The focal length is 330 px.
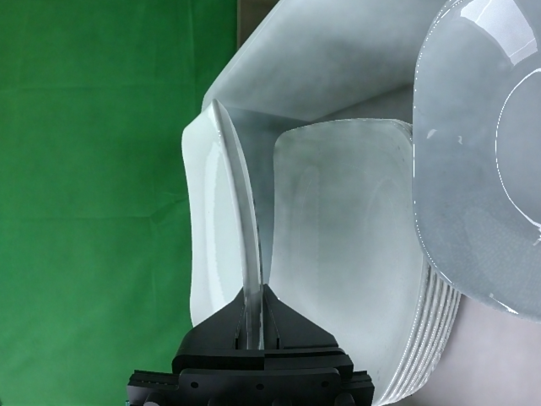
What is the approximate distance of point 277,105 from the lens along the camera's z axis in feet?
1.299

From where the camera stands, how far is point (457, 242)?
0.389 feet

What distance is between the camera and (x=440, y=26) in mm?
118

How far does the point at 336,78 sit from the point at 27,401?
0.594 metres

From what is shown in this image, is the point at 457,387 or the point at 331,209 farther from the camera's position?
the point at 331,209

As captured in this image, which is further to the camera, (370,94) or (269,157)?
(269,157)

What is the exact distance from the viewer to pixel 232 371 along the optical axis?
0.301 ft

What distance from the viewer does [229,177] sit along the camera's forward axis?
0.477 ft

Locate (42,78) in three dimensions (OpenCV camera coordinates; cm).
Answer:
(-30.9, -17.0, 35.6)

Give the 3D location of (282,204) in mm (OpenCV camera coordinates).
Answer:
(14, 2, 401)

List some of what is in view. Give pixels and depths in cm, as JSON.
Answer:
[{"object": "white plate", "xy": [235, 230], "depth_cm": 22.3}]

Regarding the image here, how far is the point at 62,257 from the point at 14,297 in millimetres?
97

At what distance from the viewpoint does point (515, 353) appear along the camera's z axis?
177 millimetres

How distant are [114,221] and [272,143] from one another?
0.240 metres

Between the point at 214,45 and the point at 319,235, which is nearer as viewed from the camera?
the point at 319,235

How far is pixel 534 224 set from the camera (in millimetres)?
103

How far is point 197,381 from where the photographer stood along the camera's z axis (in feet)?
0.293

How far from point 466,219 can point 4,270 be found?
1.619 feet
